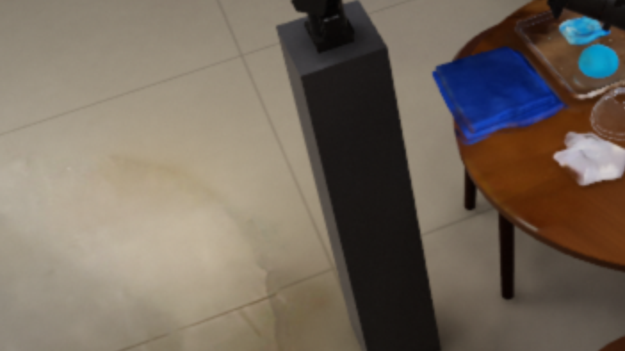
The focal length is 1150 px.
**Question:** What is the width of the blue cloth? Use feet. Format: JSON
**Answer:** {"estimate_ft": 0.5}

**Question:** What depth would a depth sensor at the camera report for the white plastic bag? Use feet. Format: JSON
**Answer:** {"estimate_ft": 4.9}

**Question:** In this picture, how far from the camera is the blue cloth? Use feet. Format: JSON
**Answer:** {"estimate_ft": 5.3}

